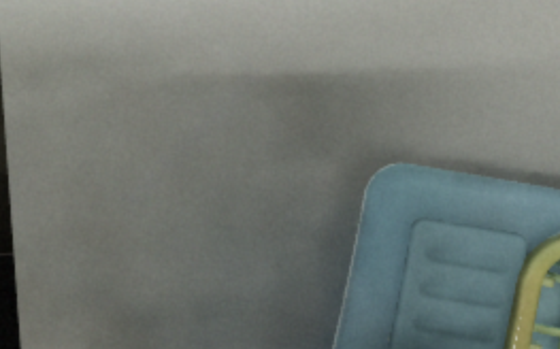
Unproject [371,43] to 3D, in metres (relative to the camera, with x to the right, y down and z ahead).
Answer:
(0.063, -0.085, 0.314)

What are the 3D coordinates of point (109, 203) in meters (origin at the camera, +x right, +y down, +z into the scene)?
(-0.111, 0.021, 0.321)

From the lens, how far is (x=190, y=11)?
0.33m

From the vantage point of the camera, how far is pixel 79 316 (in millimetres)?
317

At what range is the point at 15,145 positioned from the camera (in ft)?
1.08

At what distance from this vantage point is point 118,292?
316mm

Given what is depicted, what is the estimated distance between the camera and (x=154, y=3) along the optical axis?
0.33 meters

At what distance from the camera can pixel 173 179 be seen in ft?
1.05

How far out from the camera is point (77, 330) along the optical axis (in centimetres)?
31.7

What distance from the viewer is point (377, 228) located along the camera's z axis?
0.21m

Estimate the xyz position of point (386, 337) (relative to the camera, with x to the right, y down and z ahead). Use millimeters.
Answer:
(49, 74, 203)

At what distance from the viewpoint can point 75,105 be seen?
1.078 feet

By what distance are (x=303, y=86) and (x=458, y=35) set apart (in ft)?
0.35

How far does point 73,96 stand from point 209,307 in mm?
166
